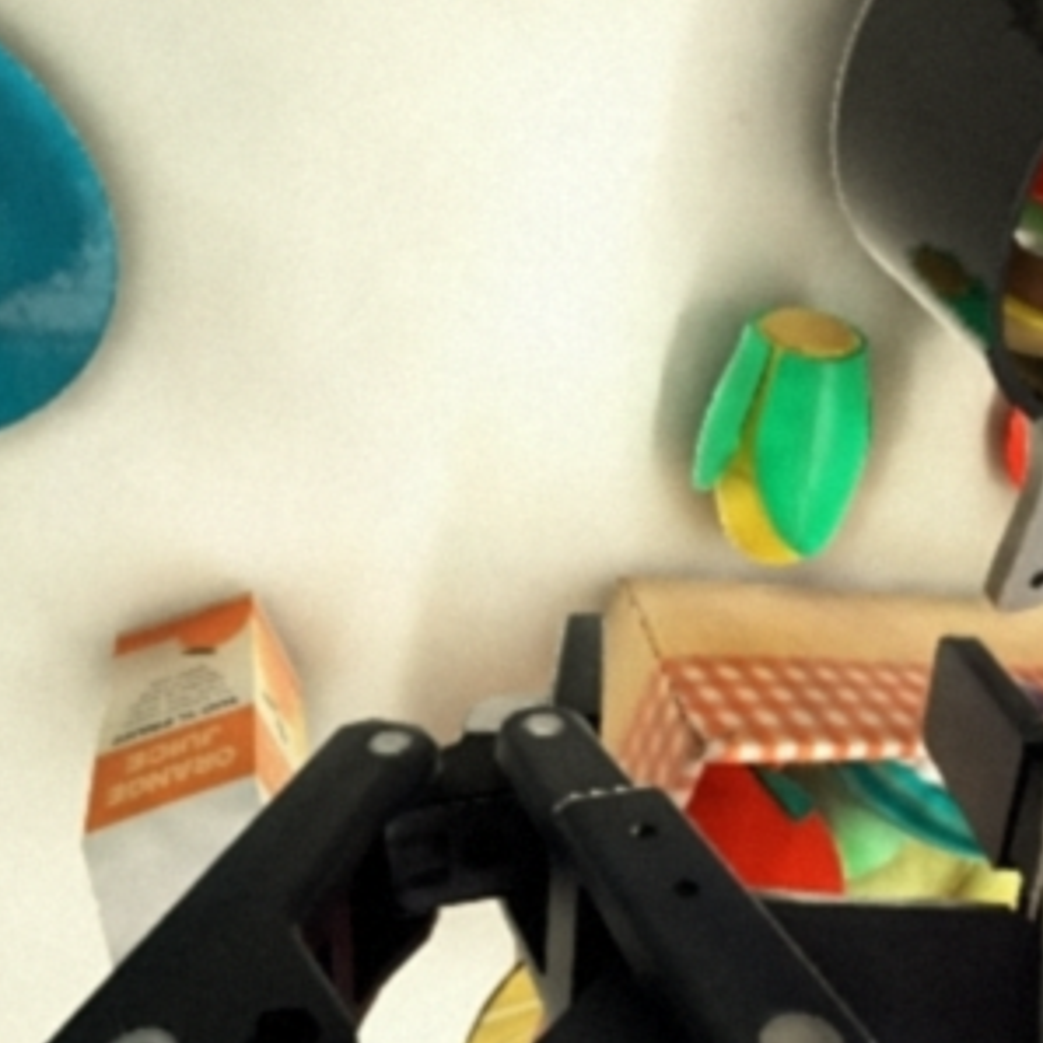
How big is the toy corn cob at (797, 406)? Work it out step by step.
Actual size: about 7.0 cm
Edges: (741, 548), (834, 315)
Apparent size = sqrt((834 - 741)^2 + (548 - 315)^2) = 251 px
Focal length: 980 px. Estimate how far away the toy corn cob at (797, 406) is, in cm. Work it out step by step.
Distance = focal length * actual size / apparent size = 980 * 7.0 / 251 = 27.3 cm
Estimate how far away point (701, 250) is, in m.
0.259
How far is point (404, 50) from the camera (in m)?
0.210
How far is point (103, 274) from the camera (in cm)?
20.9
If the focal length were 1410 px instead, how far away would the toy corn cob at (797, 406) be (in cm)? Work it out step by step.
Distance = focal length * actual size / apparent size = 1410 * 7.0 / 251 = 39.3 cm
